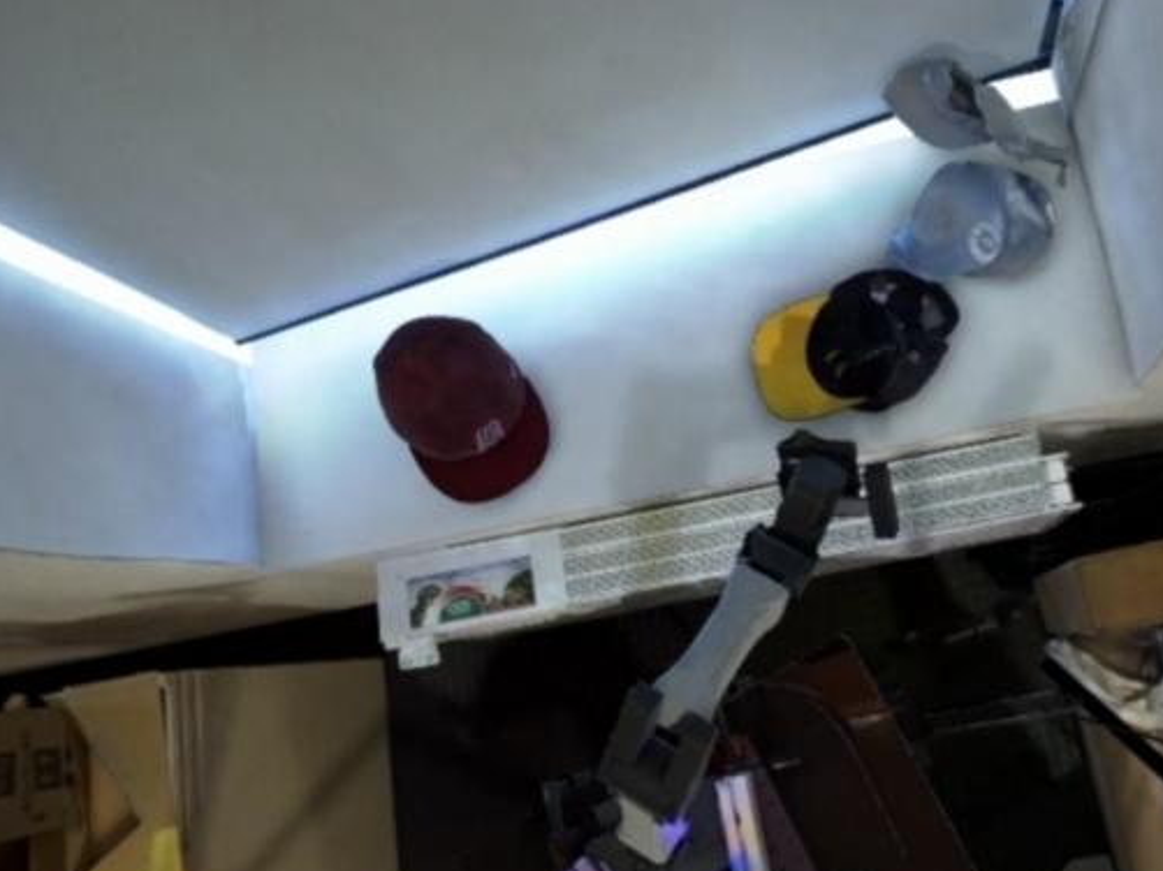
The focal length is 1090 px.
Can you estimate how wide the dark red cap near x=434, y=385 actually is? 0.18 m.
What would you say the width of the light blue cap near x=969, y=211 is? 0.21 m.
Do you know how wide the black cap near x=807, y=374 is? 0.18 m.
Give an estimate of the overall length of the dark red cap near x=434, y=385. 0.28 m.
